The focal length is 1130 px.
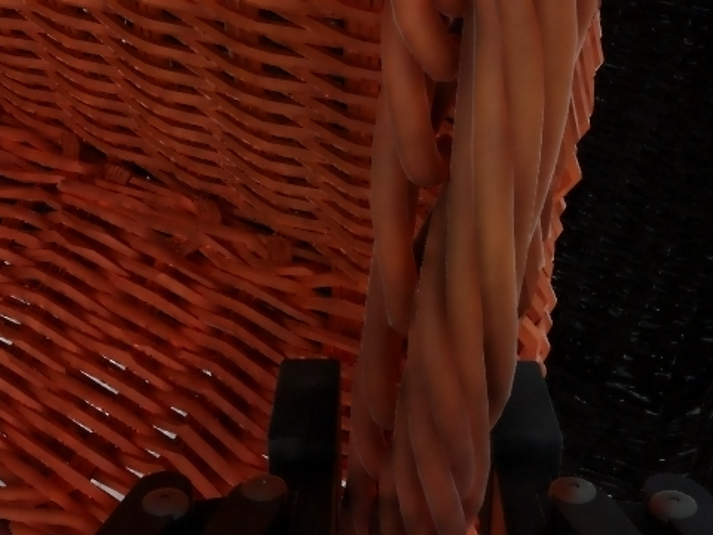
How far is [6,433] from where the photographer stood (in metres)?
0.244

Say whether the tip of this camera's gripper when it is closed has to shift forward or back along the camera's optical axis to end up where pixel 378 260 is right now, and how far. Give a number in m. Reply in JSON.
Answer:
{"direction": "back", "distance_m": 0.043}

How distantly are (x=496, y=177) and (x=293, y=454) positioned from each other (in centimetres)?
5.4

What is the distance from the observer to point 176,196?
0.839 feet

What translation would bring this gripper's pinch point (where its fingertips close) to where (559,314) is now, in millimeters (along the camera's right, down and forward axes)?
(59, -5, 221)

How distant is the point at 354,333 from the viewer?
0.238 m

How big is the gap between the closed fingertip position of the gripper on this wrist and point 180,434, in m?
0.100

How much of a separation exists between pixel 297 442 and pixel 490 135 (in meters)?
0.055

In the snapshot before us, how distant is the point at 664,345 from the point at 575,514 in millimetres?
247

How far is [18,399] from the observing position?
0.806ft

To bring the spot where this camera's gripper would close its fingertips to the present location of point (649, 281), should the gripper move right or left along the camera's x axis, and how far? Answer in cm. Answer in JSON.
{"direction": "right", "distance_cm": 8.4}

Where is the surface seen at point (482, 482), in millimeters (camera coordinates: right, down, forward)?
(12, 21, 112)

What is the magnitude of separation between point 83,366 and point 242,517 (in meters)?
0.140

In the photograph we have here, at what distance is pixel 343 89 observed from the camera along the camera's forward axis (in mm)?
200

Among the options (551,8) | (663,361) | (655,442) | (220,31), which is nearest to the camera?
(551,8)

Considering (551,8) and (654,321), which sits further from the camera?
(654,321)

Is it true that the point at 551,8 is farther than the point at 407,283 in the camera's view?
No

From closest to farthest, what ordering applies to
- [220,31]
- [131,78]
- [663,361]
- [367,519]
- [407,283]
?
1. [407,283]
2. [367,519]
3. [220,31]
4. [131,78]
5. [663,361]

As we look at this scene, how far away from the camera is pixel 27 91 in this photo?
26.1 centimetres

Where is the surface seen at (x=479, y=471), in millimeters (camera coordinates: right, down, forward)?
(12, 20, 109)

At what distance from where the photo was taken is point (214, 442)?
238mm

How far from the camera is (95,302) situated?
254 millimetres

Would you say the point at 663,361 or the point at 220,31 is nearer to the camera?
the point at 220,31

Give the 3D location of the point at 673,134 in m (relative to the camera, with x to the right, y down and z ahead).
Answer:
(0.097, -0.041, 0.346)

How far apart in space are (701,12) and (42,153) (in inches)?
8.03

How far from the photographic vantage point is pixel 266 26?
200 mm

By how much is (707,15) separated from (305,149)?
181mm
